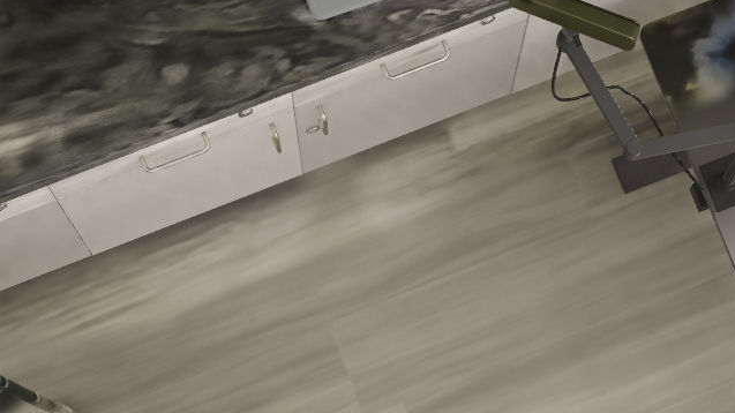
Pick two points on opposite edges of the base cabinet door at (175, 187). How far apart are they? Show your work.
Actual size: about 39.5 cm
Edge pixels: (75, 227), (297, 141)
Size in pixels = sqrt((297 - 75)^2 + (227 - 141)^2) = 238 px
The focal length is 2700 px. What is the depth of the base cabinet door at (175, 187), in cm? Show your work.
Depth = focal length * actual size / size in pixels = 2700 * 39.5 / 238 = 448.1 cm
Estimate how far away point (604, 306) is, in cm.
488.8
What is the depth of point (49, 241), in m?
4.510
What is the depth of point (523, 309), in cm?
488.3
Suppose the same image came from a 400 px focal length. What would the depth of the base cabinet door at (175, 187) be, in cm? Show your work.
Depth = focal length * actual size / size in pixels = 400 * 39.5 / 238 = 66.4 cm
